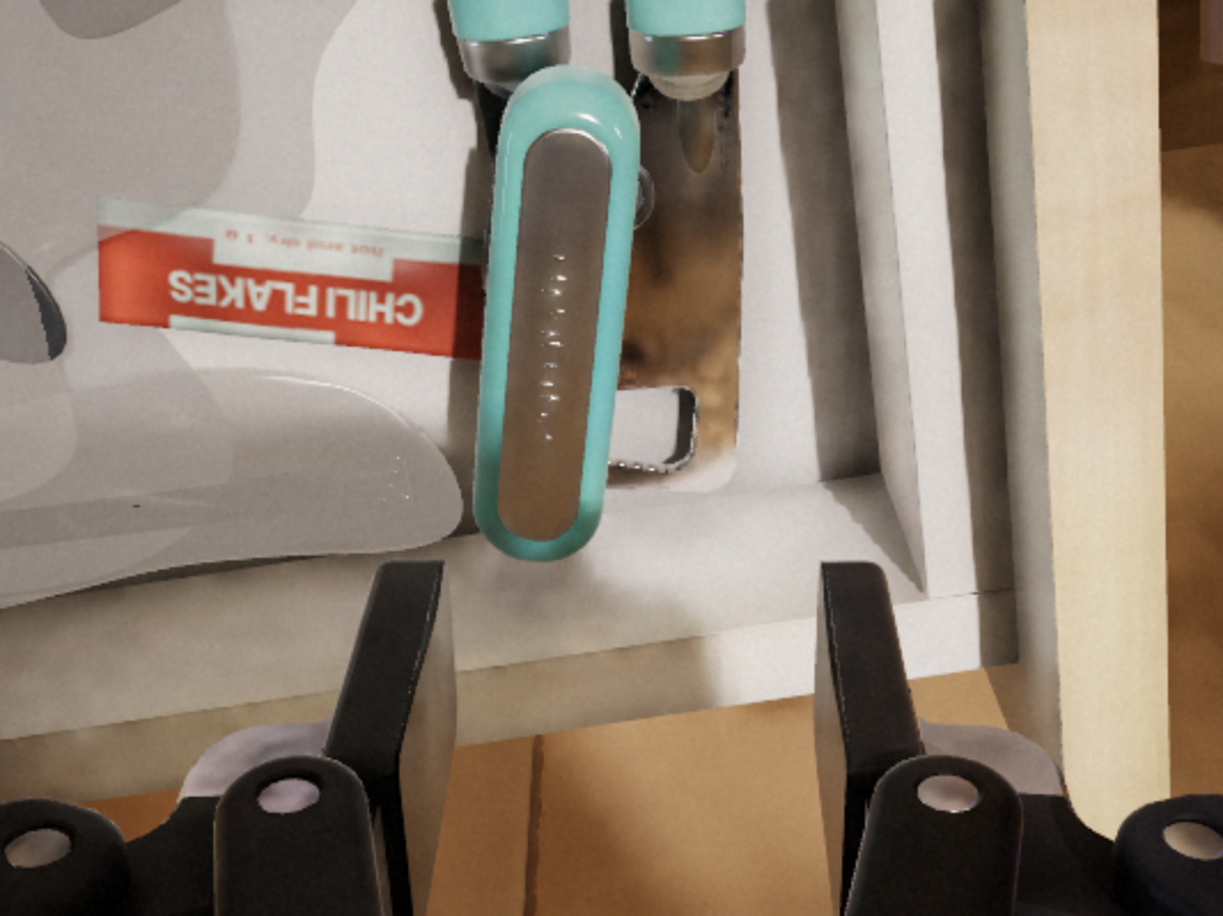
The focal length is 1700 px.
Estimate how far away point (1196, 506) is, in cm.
60.8
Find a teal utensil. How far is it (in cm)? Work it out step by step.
Pixel: (593, 221)
Edges: (596, 71), (596, 527)
Size in the image = 527 − 71 = 456 px
True size ≈ 8.1 cm
Depth = focal length × true size / size in the image = 1700 × 8.1 / 456 = 30.2 cm
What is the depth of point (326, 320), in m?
0.331
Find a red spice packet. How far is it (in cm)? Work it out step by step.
Pixel: (345, 295)
Edges: (99, 259), (481, 299)
Size in the image = √((481 − 99)² + (299 − 259)²) = 384 px
True size ≈ 7.3 cm
Depth = focal length × true size / size in the image = 1700 × 7.3 / 384 = 32.3 cm
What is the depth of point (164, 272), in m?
0.324
